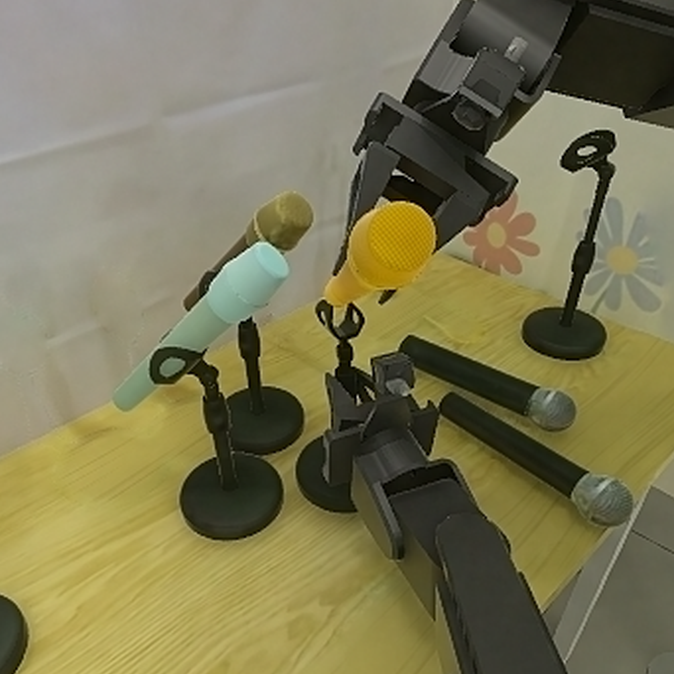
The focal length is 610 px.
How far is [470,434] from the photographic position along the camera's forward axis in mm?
697

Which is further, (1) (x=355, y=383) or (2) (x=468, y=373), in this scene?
(2) (x=468, y=373)

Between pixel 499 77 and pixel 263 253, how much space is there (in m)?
0.205

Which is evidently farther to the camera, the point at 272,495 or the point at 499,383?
the point at 499,383

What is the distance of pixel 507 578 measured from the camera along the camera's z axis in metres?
0.367

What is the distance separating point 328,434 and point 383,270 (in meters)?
0.203

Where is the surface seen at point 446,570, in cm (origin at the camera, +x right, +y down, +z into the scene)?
(7.0, 15.0, 37.8)

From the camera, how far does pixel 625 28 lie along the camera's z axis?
0.452 metres

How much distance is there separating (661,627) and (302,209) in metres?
1.261

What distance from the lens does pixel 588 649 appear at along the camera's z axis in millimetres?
1227

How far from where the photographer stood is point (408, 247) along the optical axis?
0.324m

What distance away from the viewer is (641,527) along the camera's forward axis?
1.486 m

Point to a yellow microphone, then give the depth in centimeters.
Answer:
[399, 247], 32.3 centimeters

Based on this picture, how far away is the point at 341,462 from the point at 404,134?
0.265 m

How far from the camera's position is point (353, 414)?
51.3 centimetres

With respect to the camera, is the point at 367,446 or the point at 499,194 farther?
the point at 367,446

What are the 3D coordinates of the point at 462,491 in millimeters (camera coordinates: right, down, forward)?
(95, 120, 458)

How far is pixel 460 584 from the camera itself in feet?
1.195

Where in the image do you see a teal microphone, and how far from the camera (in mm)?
[267, 270], 453 mm
